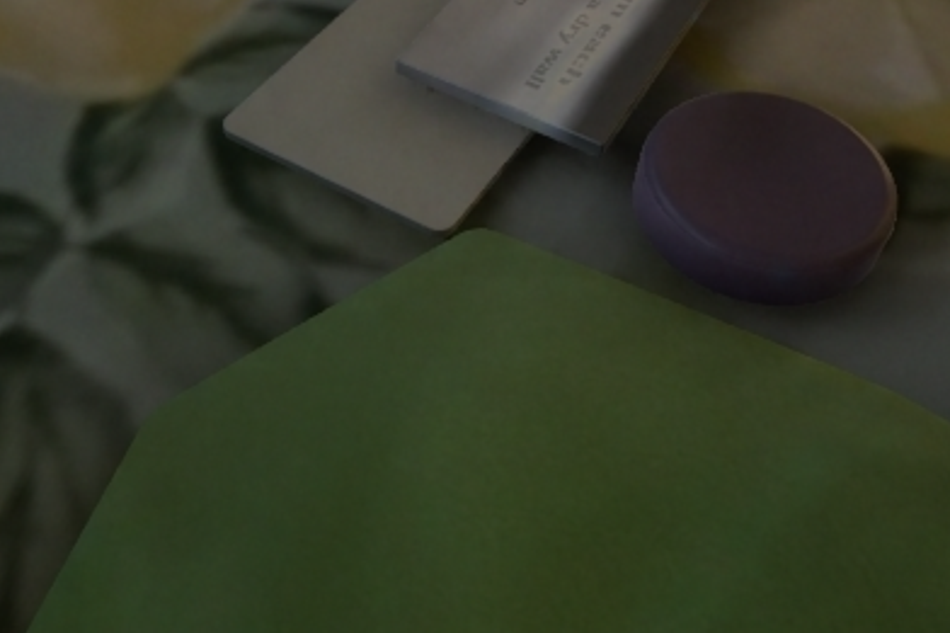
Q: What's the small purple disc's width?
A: Approximately 27 mm.
